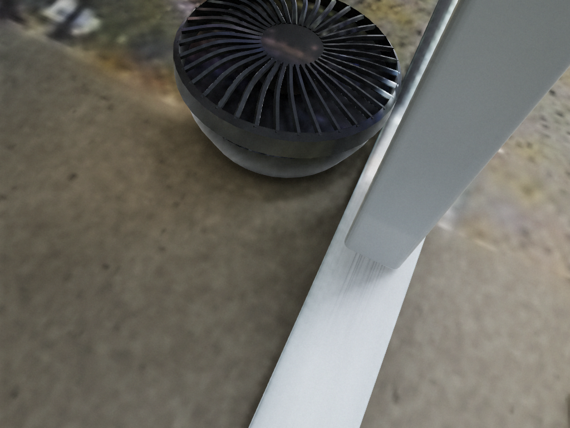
Operator: Say the depth of the floor fan at <319, 81>. Answer in mm.
Robot: 410
Operator: Say the depth of point <436, 410>. Answer in mm.
Robot: 391
Operator: Say the depth of point <555, 398>. Answer in mm.
Robot: 403
Operator: Say the depth of point <407, 416>. Answer in mm.
Robot: 387
Operator: Say the depth of point <364, 87>. Answer in mm.
Robot: 460
Operator: Say the depth of point <141, 20>. Answer in mm.
Robot: 549
Operator: Tell me the distance between point <407, 416> and the floor fan at <319, 81>. Answer in mm.
Robot: 280
